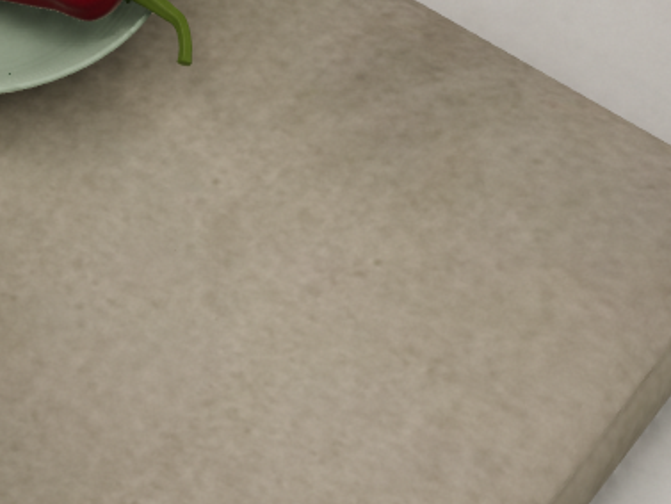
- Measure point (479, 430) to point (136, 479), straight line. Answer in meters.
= 0.14
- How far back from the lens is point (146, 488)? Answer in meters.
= 1.20
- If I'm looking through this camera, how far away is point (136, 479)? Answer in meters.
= 1.20
